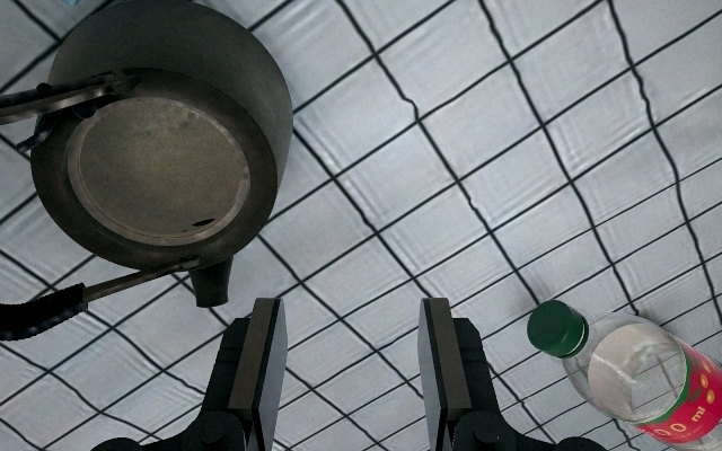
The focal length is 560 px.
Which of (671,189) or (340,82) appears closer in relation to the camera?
(340,82)

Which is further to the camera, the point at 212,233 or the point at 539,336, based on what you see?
the point at 539,336

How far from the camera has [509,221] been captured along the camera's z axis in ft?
0.954

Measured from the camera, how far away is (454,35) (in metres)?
0.236

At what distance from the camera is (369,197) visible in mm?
273

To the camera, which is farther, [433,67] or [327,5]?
[433,67]

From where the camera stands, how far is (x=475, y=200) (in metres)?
0.280

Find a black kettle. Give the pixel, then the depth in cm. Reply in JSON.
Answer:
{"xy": [165, 195], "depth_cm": 25.0}

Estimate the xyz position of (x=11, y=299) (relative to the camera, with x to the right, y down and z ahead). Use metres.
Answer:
(-0.170, 0.036, 0.273)

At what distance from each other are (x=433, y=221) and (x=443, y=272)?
0.114 ft

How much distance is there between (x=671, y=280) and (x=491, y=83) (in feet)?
0.616

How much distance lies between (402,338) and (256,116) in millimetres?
190

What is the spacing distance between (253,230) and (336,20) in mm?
91

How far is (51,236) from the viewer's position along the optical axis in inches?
10.14

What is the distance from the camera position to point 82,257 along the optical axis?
26.7 centimetres

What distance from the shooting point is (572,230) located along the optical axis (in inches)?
11.92

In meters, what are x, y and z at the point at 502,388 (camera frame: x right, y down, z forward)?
(0.095, 0.110, 0.376)

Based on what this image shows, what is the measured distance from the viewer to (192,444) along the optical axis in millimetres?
109
